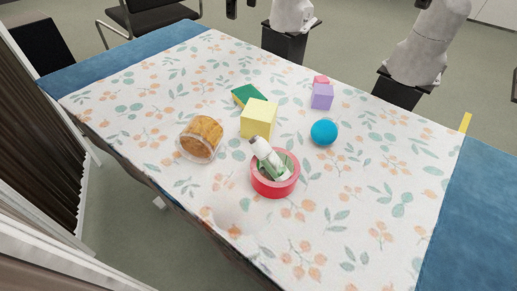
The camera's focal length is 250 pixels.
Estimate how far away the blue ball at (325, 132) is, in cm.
54.5
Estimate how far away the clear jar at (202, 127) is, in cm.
52.6
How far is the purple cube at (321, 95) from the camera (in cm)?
66.3
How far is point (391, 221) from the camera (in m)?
0.474
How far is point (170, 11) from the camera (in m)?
1.623
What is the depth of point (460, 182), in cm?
54.4
